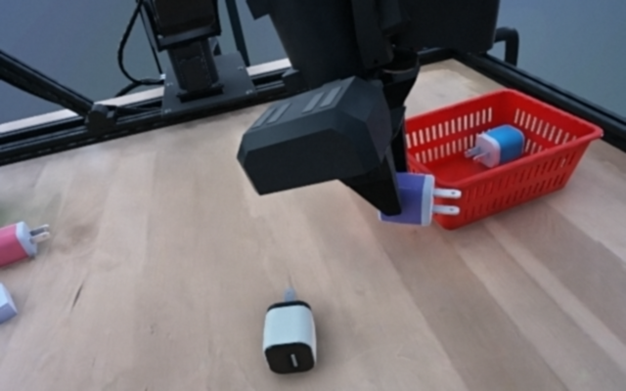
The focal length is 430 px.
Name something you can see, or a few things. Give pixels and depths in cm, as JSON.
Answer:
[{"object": "blue charger plug", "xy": [496, 149], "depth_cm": 38.0}, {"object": "pink charger plug", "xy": [15, 245], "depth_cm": 37.8}, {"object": "white charger plug", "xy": [284, 345], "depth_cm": 24.3}, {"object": "red basket", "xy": [479, 186], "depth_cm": 31.4}, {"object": "purple charger plug", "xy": [417, 192], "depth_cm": 26.2}]

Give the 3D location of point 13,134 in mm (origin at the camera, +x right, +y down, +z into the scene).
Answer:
(-412, -84, 593)

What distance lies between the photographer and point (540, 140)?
1.250 ft

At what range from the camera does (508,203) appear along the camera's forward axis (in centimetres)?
34.4

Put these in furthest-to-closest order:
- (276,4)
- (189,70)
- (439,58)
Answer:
(439,58) > (189,70) > (276,4)

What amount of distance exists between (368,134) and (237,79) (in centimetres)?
50.1

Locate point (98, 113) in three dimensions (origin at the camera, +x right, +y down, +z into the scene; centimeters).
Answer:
(-27.4, -10.4, 55.0)

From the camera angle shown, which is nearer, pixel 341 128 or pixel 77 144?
pixel 341 128

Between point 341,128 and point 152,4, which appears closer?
point 341,128

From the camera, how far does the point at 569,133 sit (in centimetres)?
35.2

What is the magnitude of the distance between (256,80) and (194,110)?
0.389ft

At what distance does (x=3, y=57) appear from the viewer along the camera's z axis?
49.5 centimetres

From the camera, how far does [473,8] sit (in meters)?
0.185

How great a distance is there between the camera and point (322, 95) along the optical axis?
0.180m

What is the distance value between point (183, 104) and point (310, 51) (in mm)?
404

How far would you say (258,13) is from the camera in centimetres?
21.5

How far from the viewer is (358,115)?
0.532 ft

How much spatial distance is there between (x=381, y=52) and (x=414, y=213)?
10.6cm
